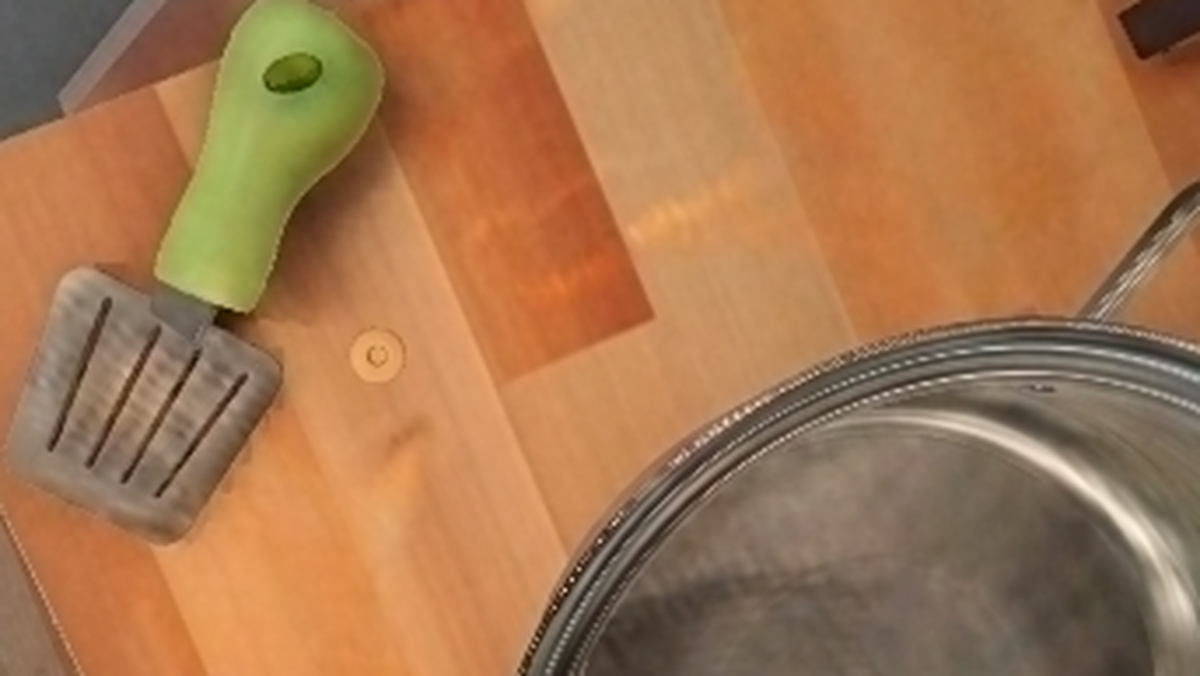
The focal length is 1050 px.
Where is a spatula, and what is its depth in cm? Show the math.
Pixel: (267, 148)
Endpoints: (84, 509), (331, 14)
Size in the image = √((331 − 84)² + (509 − 14)²) = 553 px
Physical size ≈ 8.3 cm
Distance = focal length × physical size ÷ size in the image = 1050 × 8.3 ÷ 553 = 15.8 cm
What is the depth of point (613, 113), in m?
0.170
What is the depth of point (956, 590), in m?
0.125
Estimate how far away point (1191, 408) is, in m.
0.096
